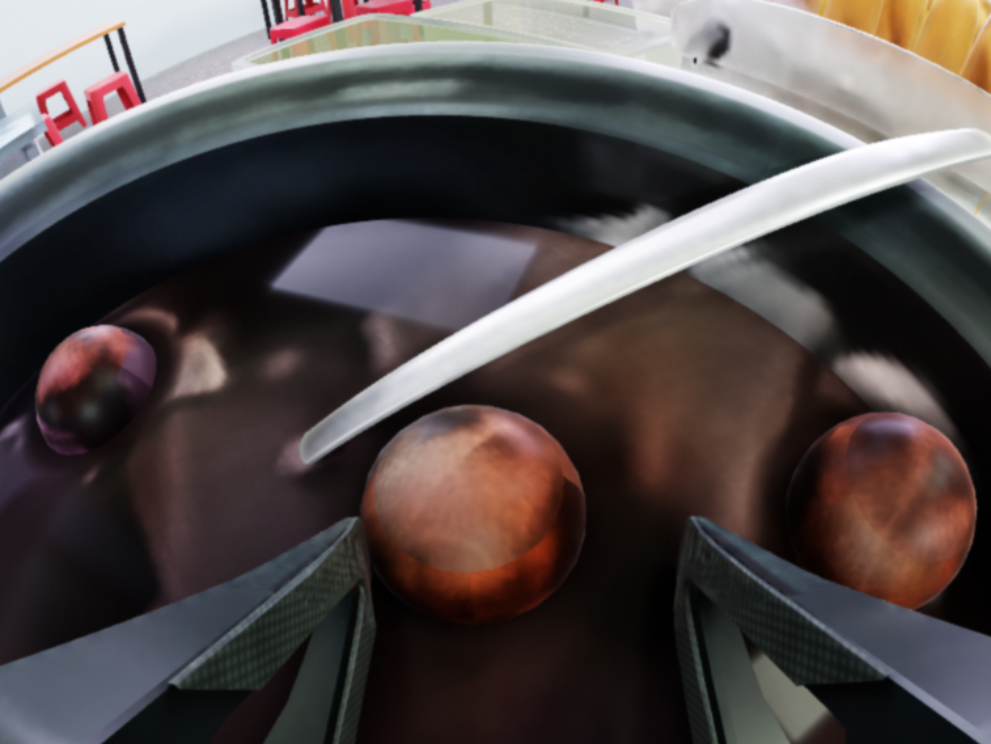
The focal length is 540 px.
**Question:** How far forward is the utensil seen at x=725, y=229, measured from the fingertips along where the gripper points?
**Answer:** The utensil seen at x=725, y=229: 2.4 centimeters.

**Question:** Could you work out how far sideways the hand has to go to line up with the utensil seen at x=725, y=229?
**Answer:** Around 4.0 centimeters right.

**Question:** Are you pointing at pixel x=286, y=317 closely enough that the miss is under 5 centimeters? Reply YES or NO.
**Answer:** NO

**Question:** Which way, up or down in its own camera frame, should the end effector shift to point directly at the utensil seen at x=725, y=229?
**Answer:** That's a move up.

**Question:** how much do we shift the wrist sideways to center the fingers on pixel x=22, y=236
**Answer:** Looks like 15.8 centimeters left.

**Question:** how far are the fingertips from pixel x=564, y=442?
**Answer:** Approximately 3.4 centimeters.

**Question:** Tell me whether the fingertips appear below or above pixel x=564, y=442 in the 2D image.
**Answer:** In the 2D image, the fingertips are below pixel x=564, y=442.

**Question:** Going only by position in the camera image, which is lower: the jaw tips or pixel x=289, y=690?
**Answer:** In the camera image, pixel x=289, y=690 appears lower than the jaw tips.

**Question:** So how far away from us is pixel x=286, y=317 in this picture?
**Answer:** Roughly 15.2 centimeters.

